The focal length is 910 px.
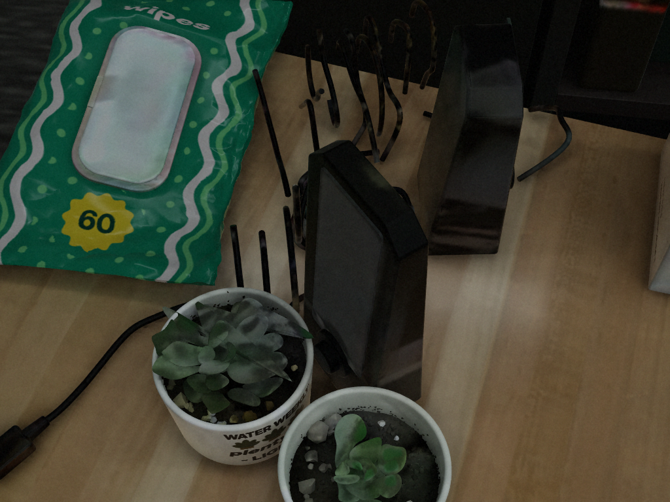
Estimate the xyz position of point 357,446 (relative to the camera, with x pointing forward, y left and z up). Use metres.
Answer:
(0.436, -0.011, -0.093)

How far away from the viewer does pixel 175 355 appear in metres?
0.454

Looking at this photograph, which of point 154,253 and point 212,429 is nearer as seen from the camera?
point 212,429

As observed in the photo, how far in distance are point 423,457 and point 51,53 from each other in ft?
1.214

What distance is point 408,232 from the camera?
36.5cm

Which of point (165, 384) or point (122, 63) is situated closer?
point (165, 384)

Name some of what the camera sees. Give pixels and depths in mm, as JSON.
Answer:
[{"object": "black speaker", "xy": [364, 268], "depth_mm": 394}, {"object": "black usb cable", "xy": [24, 445], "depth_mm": 482}]

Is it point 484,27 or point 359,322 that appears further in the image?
point 484,27

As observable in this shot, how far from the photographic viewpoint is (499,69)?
1.463 feet

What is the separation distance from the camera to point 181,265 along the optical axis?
1.727 feet

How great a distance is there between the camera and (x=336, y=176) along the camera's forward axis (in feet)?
1.243

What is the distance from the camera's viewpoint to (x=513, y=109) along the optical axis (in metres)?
0.442

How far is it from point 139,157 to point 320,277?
0.183 meters

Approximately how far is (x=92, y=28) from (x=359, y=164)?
1.007 feet

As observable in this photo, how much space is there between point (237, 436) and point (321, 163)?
146 millimetres

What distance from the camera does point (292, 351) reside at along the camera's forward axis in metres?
0.472

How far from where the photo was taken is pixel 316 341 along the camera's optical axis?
50.0 centimetres

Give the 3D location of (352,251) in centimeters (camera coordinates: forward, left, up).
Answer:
(39.7, -0.8, 0.0)
